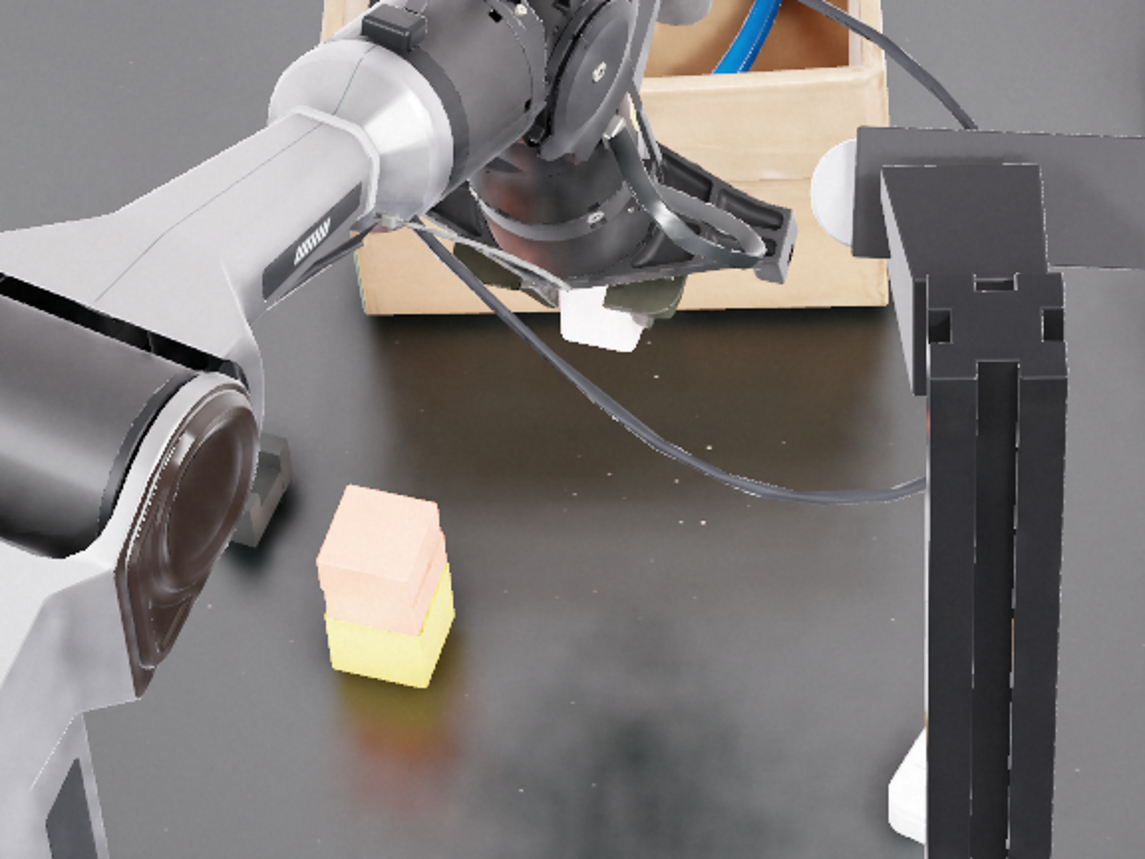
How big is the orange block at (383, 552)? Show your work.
Real span ~ 4.7 cm
Endpoints: (367, 626), (396, 495)
Apparent span = sqrt((396 - 367)**2 + (626 - 495)**2) = 134 px
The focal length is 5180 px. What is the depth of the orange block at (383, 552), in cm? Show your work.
Distance from the camera = focal length * real span / apparent span = 5180 * 4.7 / 134 = 181.7 cm
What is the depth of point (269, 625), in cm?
184.6
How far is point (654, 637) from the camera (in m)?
1.833
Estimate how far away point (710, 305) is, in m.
1.914
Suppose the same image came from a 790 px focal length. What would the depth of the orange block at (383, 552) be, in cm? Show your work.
Distance from the camera = focal length * real span / apparent span = 790 * 4.7 / 134 = 27.7 cm
